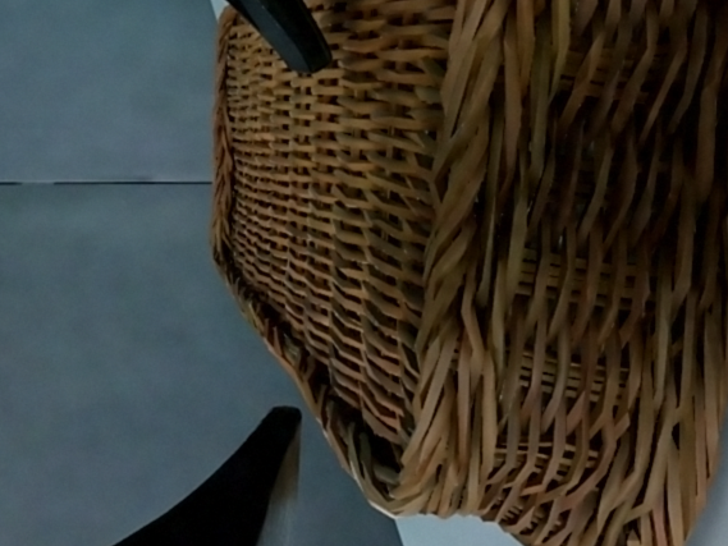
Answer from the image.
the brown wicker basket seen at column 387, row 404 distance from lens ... 0.164 m
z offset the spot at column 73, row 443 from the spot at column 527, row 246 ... 0.207 m
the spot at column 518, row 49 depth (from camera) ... 0.108 m
